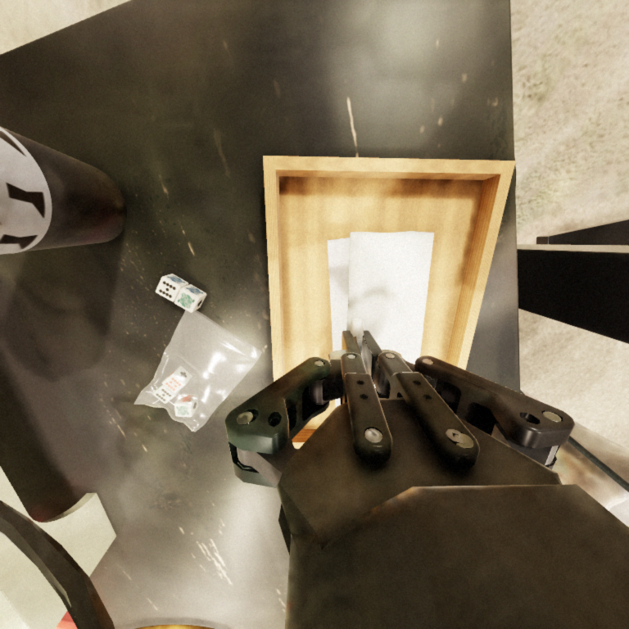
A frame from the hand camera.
- depth diff the wooden tray wall @ column 493, row 202 - the spot at column 330, row 499: 10.6cm
- Euclidean the wooden tray wall @ column 493, row 202–the clear packet @ column 205, row 354: 25.7cm
- the clear packet @ column 205, row 354 depth from viewpoint: 21.0cm
- 3D dist the spot at column 46, row 372 to the spot at column 549, row 412: 37.8cm
- distance camera to the spot at column 551, row 149: 51.5cm
